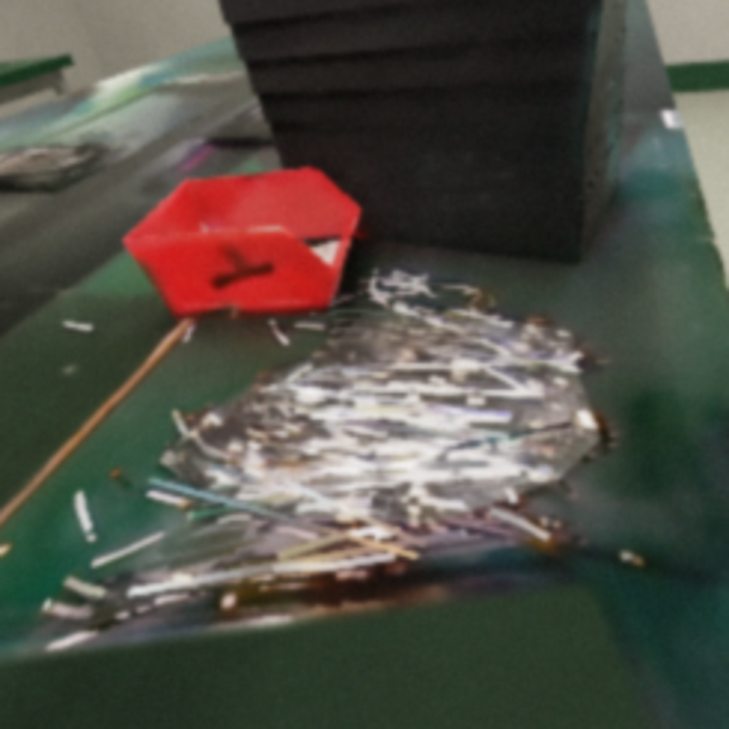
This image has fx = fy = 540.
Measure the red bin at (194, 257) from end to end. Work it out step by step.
Physical size ≈ 16.4 cm
Endpoints: (134, 258), (353, 236)
Size in the image = √((353 − 134)² + (258 − 236)²) = 220 px
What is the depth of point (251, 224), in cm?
44.3
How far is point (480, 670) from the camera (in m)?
0.184
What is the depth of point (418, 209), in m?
0.416
